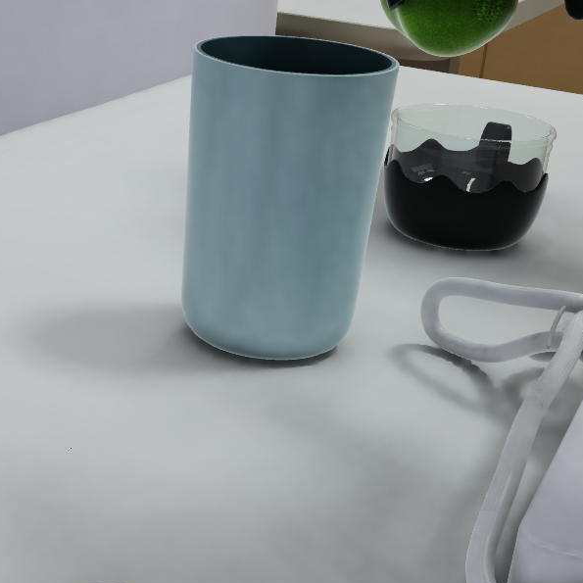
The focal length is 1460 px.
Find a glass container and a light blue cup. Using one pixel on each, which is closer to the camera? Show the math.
Glass container: at (499, 164), depth ≈ 64.0 cm
Light blue cup: at (298, 120), depth ≈ 48.4 cm
Comparison: 48.4 < 64.0
Closer: light blue cup
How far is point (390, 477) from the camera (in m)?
0.446
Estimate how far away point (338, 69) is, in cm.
53.8
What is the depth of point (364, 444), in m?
0.467
